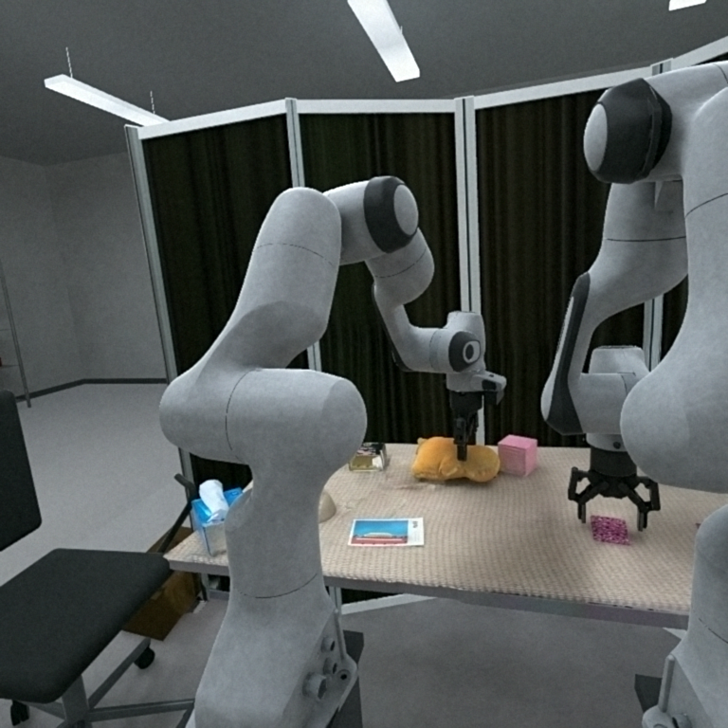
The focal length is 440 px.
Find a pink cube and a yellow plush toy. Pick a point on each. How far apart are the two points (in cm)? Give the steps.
Pink cube: pixel (516, 455), depth ~ 106.8 cm
Yellow plush toy: pixel (485, 462), depth ~ 101.4 cm
Difference across the image ~ 8.8 cm
Depth difference = 106.8 - 101.4 = 5.4 cm
Distance = sqrt(difference across the image**2 + depth difference**2) = sqrt(8.8**2 + 5.4**2) = 10.3 cm
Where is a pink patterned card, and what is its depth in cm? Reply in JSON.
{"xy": [615, 534], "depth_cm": 80.8}
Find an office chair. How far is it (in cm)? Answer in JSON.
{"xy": [52, 630], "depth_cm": 99.8}
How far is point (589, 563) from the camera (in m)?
0.739
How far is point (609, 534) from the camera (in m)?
0.809
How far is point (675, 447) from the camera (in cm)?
34.7
